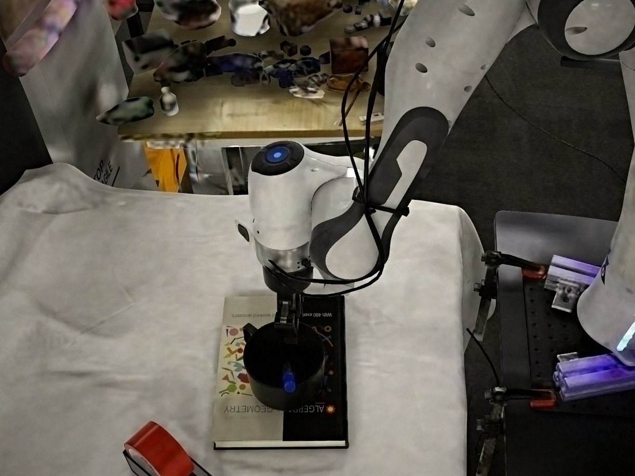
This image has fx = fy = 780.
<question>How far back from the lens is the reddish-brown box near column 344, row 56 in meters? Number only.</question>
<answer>1.72</answer>
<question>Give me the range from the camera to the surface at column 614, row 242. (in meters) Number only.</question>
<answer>1.14</answer>
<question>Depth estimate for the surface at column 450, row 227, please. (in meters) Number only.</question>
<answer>1.53</answer>
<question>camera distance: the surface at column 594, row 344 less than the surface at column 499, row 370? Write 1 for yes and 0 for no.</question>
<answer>1</answer>
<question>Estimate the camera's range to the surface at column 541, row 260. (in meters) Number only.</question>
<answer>1.43</answer>
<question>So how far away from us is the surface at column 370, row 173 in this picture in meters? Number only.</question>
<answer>0.91</answer>
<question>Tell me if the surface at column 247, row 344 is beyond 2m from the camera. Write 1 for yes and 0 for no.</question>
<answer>0</answer>
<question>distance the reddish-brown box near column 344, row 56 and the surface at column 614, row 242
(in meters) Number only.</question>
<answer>0.80</answer>
